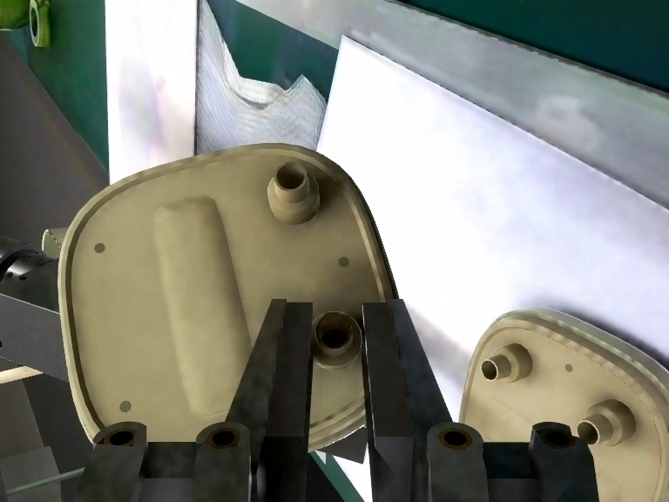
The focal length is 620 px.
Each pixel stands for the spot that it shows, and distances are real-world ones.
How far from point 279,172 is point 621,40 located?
0.565ft

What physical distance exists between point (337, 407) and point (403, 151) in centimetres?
21.0

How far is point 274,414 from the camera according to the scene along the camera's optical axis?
0.129 meters

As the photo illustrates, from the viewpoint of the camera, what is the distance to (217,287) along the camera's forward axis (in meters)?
0.196

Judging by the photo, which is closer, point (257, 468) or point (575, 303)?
point (257, 468)

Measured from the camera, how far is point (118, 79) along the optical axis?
0.780 metres

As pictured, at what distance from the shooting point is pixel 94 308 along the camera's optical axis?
0.196 meters

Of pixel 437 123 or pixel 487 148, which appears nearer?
pixel 487 148

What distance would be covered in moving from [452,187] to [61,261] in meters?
0.206

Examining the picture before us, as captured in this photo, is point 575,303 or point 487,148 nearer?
point 575,303

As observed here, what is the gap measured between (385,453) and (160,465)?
43mm

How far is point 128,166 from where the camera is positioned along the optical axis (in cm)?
78.8

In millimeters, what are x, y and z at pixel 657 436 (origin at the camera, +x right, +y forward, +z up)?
(121, 233, -69)

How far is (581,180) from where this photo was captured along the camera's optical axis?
272 millimetres

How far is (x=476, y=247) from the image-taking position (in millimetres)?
326

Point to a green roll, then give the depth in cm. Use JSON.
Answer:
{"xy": [40, 11], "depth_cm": 103.3}

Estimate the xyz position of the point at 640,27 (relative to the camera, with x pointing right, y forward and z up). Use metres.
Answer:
(0.127, 0.259, 0.093)

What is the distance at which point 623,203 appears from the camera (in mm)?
258
